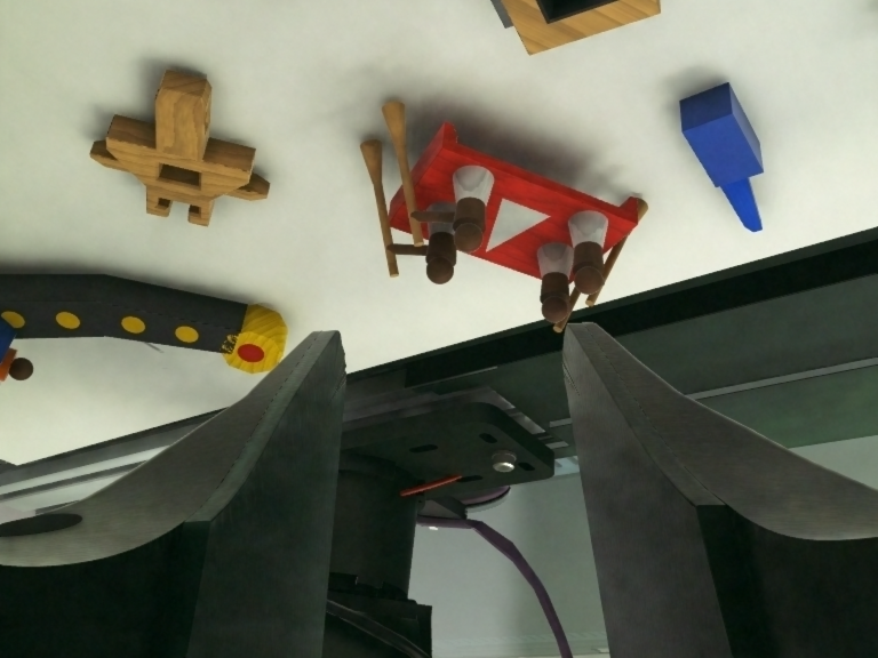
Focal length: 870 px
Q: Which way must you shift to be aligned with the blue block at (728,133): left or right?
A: For the blue block at (728,133), it's right.
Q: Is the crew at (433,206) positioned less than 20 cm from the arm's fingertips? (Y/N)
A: Y
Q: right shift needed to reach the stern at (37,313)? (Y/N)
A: N
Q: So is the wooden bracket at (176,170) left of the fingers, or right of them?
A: Going by the photo, left.
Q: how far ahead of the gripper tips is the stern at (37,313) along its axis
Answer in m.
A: 0.111 m along the approach axis.
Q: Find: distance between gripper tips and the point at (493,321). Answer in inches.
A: It's 8.5 in.
